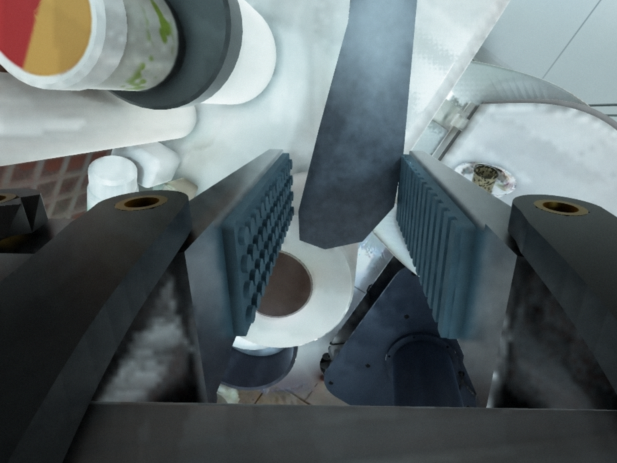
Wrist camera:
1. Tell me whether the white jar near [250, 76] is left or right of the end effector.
Left.
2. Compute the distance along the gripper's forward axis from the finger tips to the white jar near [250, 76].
15.2 centimeters.
